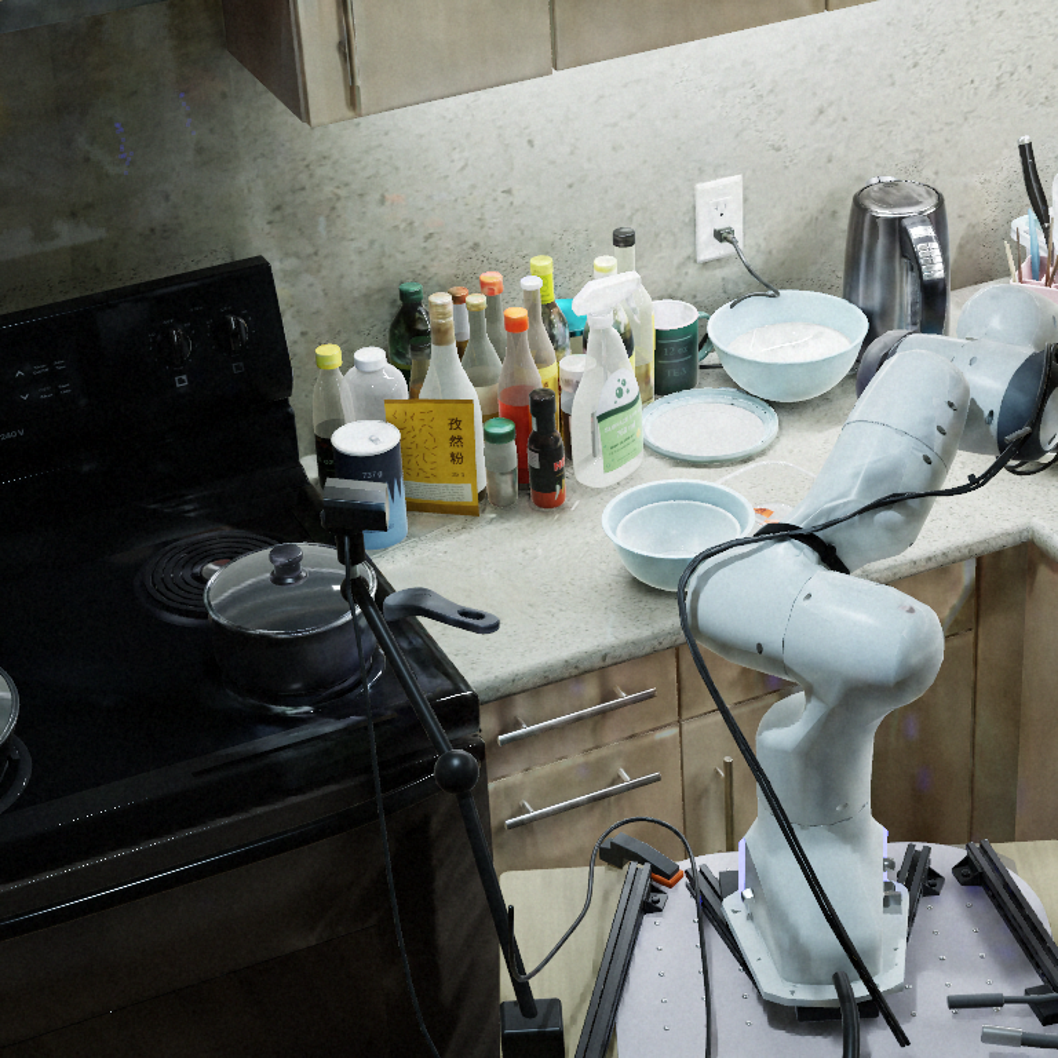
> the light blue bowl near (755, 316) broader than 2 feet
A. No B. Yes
A
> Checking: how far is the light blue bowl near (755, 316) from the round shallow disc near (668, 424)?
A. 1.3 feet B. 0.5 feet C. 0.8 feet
C
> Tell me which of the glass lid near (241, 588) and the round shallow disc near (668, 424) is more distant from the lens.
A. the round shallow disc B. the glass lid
A
